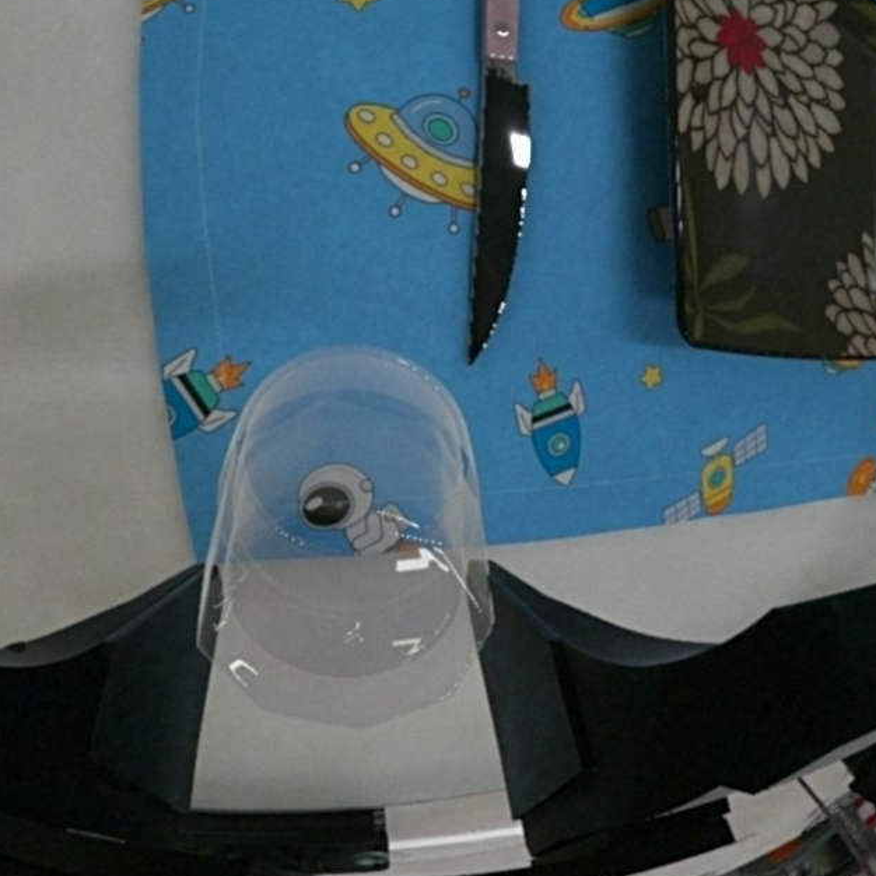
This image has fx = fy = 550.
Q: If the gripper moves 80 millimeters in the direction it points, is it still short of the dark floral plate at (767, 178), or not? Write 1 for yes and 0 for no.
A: 1
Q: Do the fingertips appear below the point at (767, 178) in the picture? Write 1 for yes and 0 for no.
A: 1.
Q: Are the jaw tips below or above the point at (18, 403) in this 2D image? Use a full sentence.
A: In the 2D image, the jaw tips are below the point at (18, 403).
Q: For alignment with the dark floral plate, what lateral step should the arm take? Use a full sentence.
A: The lateral shift required before the jaws line up with the dark floral plate is 185 millimeters right.
